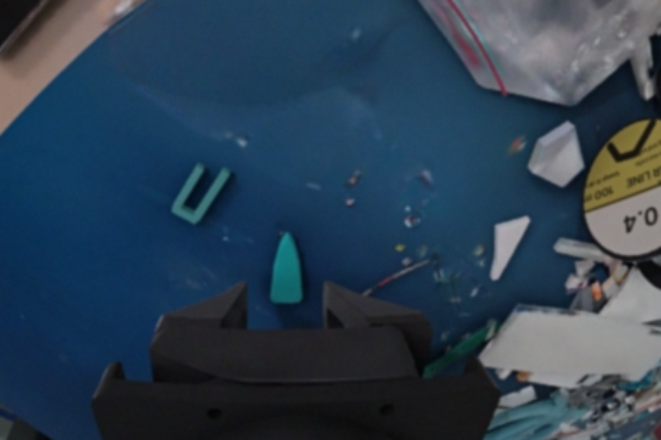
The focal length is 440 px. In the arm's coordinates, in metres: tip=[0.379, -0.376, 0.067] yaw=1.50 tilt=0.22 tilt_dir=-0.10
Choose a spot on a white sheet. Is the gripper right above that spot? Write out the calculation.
White sheet: at (541, 351)
Going straight down, the gripper lands at: (284, 279)
Gap right in the picture ≈ 0.157 m
Gap up in the picture ≈ -0.056 m
Picture right, in the arm's axes = (cos(yaw), sin(yaw)) = (cos(1.50), sin(1.50)) = (0.071, 0.997)
Picture up, in the arm's axes = (-sin(yaw), cos(yaw)) = (-0.997, 0.071)
Move = gap right × picture right + gap up × picture up = 0.157 × (0.071, 0.997) + (-0.056) × (-0.997, 0.071) = (0.067, 0.153) m
Target = tip + move = (0.379, -0.376) + (0.067, 0.153) = (0.446, -0.223) m
Distance to move = √(0.067² + 0.153²) = 0.167 m
Lined up (within 0.02 m)? 0.167 ≥ 0.02, so no
